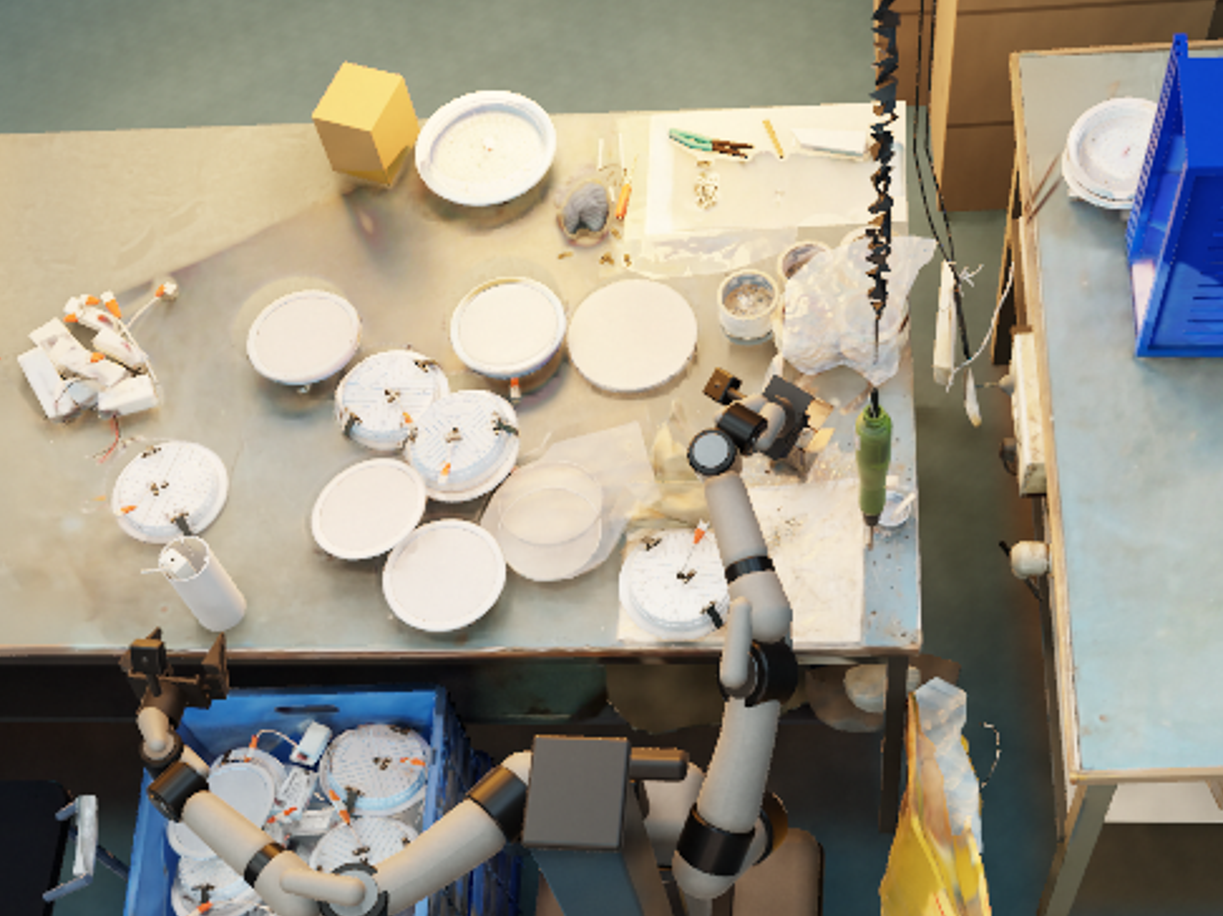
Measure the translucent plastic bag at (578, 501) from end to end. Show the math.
Actual span ≈ 24.6 cm
Endpoints: (503, 552), (646, 457)
Apparent span = sqrt((646 - 503)^2 + (552 - 457)^2) = 172 px
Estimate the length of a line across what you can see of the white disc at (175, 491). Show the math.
Actual span ≈ 16.6 cm
Endpoints: (113, 491), (225, 491)
Apparent span = 225 - 113 = 112 px
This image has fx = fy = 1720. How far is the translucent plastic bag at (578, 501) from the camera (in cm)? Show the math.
Depth = focal length * actual span / apparent span = 1720 * 24.6 / 172 = 246.0 cm
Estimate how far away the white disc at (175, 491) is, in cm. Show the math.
Depth = focal length * actual span / apparent span = 1720 * 16.6 / 112 = 254.9 cm
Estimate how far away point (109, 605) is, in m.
2.508
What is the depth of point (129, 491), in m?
2.570
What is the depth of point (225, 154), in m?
2.892
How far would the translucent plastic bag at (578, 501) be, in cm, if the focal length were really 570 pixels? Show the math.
Depth = focal length * actual span / apparent span = 570 * 24.6 / 172 = 81.5 cm
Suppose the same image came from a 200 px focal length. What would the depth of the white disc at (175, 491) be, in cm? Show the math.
Depth = focal length * actual span / apparent span = 200 * 16.6 / 112 = 29.6 cm
